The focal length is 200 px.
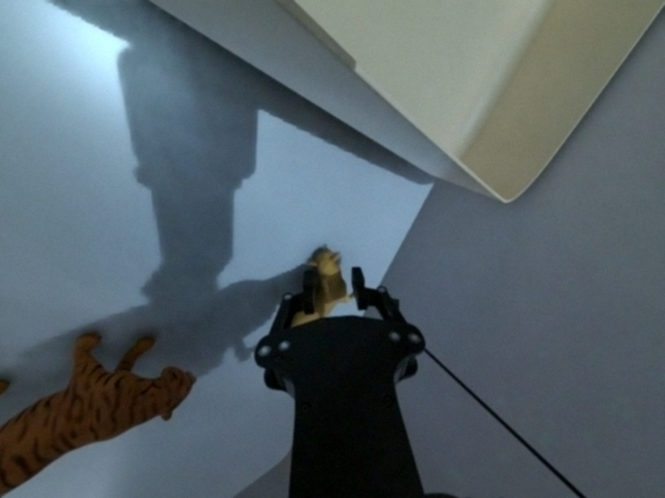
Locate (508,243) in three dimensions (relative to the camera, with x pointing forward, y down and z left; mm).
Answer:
(195, -5, -166)

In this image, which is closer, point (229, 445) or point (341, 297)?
point (341, 297)

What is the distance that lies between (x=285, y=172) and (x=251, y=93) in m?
0.042

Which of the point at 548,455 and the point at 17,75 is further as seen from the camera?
the point at 548,455

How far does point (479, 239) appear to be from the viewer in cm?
21.2

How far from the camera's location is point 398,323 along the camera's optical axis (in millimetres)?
118

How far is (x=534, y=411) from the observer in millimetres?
181

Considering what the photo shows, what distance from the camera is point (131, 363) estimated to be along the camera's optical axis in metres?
0.119

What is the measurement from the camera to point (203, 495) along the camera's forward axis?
0.311 metres

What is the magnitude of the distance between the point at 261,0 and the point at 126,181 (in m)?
0.098

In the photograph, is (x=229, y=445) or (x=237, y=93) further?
(x=229, y=445)

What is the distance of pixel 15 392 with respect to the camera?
10.5 centimetres

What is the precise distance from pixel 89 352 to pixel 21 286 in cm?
4.3

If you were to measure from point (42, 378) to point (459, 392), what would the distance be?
326 mm

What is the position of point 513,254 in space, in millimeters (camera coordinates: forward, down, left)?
(192, 5, -169)

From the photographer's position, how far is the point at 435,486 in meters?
0.240

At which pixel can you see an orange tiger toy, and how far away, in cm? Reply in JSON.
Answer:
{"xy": [22, 450], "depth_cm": 7.7}

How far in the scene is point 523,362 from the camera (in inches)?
7.33
